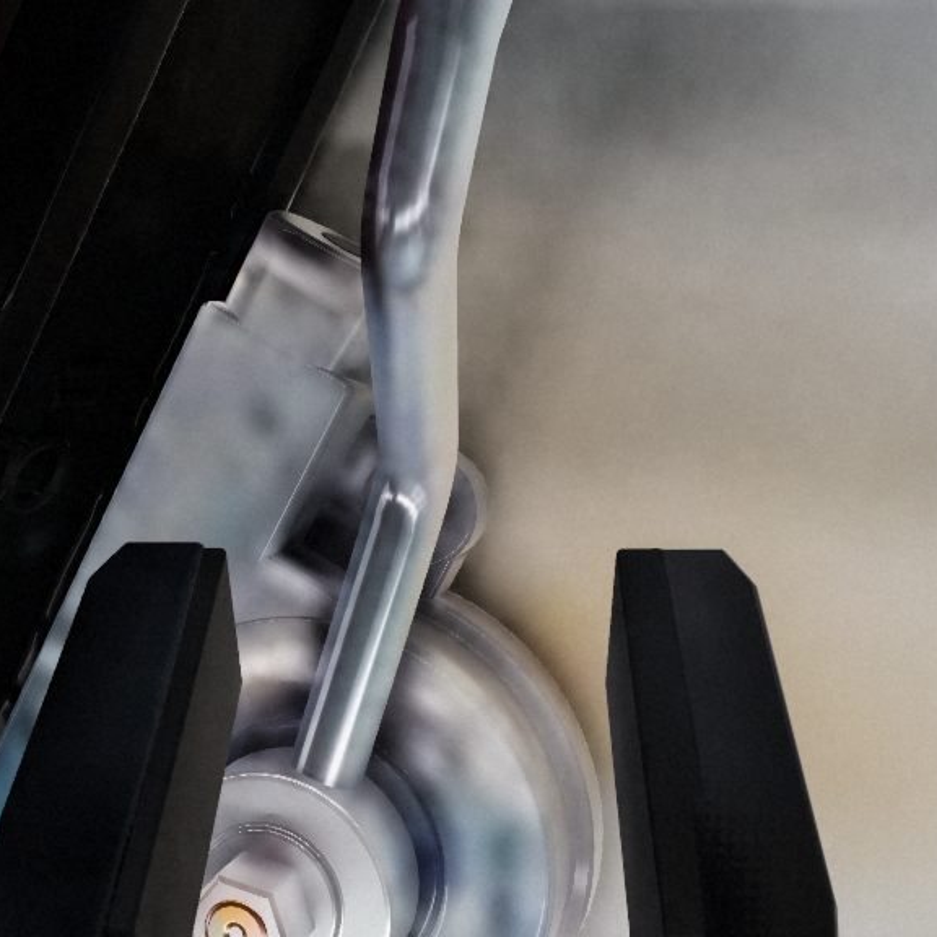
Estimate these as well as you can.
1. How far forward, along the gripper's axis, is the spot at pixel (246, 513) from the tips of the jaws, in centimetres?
5.9cm along the approach axis.
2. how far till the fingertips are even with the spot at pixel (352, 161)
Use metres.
Close to 0.098m.
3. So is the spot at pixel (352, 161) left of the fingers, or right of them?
left
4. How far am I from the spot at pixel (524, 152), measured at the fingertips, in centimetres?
9.3cm, roughly.
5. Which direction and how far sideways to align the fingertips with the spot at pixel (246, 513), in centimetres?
Looks like 2.9cm to the left.
